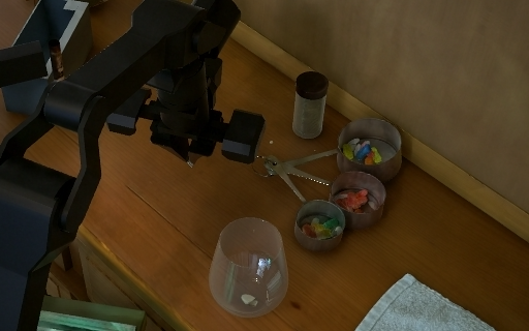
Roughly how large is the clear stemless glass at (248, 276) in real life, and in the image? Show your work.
Actual size ≈ 11.1 cm
Edge pixels: (248, 217), (248, 317)
Apparent size = 317 − 217 = 100 px
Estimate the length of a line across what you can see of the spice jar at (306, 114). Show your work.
Actual size ≈ 4.1 cm
Edge pixels: (293, 113), (323, 117)
Apparent size = √((323 − 293)² + (117 − 113)²) = 30 px
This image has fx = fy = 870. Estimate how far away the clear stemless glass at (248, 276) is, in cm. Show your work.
Distance = focal length × actual size / apparent size = 870 × 11.1 / 100 = 96.6 cm
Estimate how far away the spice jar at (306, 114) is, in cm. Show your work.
Distance = focal length × actual size / apparent size = 870 × 4.1 / 30 = 118.9 cm
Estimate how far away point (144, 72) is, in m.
0.832
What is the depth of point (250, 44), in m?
1.311
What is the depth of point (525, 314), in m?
1.024
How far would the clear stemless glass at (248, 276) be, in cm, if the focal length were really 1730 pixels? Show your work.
Distance = focal length × actual size / apparent size = 1730 × 11.1 / 100 = 192.0 cm
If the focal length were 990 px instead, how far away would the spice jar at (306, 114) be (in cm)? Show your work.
Distance = focal length × actual size / apparent size = 990 × 4.1 / 30 = 135.3 cm
